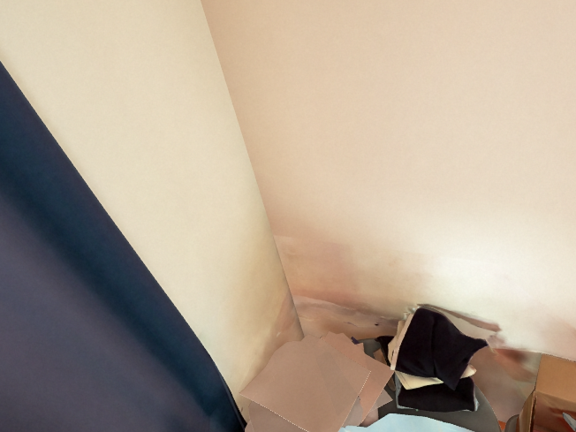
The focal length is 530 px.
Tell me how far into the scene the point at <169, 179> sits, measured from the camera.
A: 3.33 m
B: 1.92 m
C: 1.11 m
C
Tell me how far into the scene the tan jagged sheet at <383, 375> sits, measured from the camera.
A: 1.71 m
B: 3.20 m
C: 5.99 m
A
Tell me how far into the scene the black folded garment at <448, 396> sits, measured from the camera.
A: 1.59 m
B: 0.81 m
A
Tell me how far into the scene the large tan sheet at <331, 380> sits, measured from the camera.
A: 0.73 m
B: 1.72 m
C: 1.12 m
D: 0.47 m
B
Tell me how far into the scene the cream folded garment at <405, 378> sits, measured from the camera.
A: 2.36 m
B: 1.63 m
B
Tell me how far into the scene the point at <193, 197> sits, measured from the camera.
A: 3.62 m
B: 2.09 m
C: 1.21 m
C
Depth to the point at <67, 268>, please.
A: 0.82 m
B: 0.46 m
A
